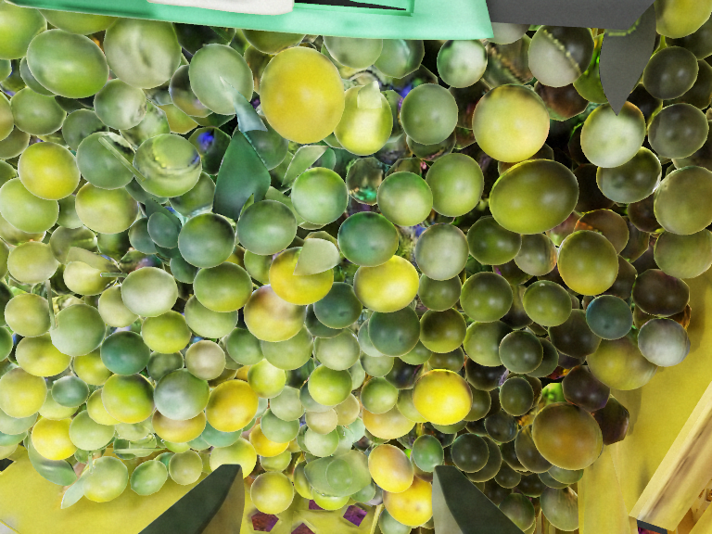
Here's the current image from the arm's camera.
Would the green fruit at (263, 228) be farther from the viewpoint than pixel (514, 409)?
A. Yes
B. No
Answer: B.
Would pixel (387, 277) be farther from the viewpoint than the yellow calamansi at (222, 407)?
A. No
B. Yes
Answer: A.
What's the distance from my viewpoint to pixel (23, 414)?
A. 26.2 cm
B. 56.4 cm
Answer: A.
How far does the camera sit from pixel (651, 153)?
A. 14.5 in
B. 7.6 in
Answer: B.
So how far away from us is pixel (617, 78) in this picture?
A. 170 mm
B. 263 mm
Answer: A.
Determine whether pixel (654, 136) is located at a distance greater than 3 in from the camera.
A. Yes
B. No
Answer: A.
